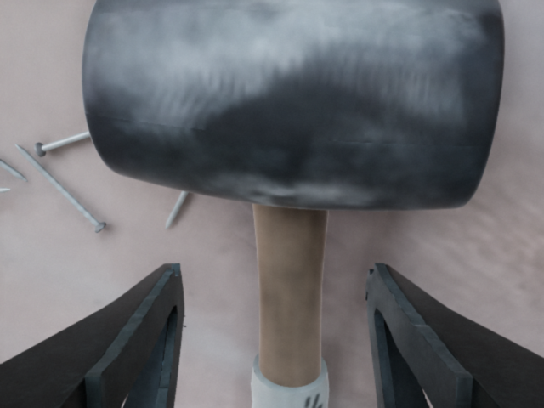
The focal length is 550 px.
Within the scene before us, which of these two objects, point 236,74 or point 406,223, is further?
point 406,223

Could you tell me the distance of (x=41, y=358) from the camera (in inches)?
3.58

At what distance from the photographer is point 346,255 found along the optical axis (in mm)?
182

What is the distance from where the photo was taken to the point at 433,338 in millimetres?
98

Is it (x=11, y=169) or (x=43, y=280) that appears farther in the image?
(x=43, y=280)

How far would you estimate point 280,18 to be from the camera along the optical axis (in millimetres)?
101

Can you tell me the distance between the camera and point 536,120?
0.149 meters

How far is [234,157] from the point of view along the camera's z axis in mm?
108

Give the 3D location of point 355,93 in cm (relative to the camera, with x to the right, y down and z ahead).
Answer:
(1.5, -2.0, 9.8)

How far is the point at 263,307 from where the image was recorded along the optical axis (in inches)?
6.41

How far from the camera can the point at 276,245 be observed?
0.144 meters

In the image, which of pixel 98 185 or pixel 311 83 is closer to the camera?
pixel 311 83

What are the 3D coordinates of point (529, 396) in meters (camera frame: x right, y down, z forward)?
(0.037, 0.028, 0.079)

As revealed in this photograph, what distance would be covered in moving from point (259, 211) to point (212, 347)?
9.3cm

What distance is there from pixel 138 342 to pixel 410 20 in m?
0.078

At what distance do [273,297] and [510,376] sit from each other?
0.081 meters

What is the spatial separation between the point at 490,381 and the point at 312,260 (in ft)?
0.227
